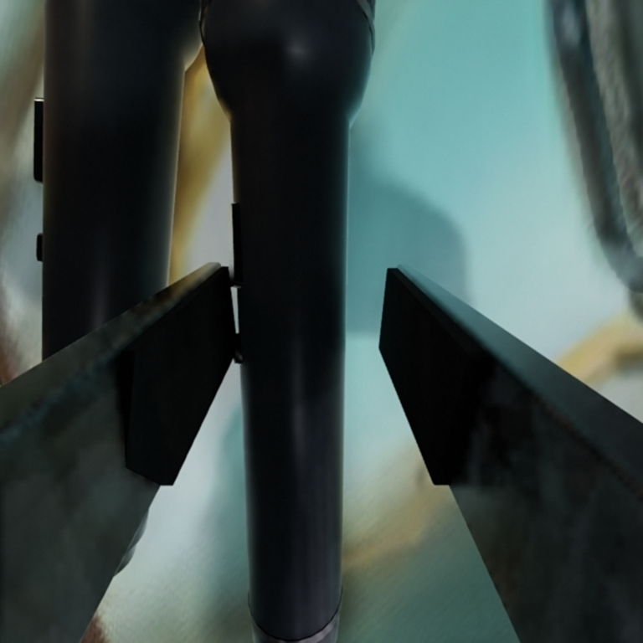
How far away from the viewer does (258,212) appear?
7.6 cm

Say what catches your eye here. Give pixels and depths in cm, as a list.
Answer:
- black microphone (300, 124): 7.2 cm

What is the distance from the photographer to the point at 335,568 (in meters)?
0.095

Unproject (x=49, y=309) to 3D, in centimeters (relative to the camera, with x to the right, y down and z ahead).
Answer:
(-7.8, -0.3, 8.5)

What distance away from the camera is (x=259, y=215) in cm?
7.6

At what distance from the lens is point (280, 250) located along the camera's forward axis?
7.6cm

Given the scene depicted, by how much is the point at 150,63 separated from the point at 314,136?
54mm

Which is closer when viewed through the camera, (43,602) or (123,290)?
(43,602)

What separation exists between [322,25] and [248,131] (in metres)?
0.028

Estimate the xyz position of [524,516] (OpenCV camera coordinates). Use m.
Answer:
(0.024, 0.023, 0.035)

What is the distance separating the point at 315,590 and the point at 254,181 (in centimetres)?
11.9

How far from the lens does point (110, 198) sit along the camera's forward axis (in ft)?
0.269

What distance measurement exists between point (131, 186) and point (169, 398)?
0.068 m

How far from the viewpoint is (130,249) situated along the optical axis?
0.286 feet

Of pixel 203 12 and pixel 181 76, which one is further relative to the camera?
pixel 181 76

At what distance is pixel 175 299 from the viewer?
0.059m

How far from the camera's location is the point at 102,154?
80 millimetres

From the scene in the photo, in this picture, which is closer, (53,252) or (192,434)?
(192,434)
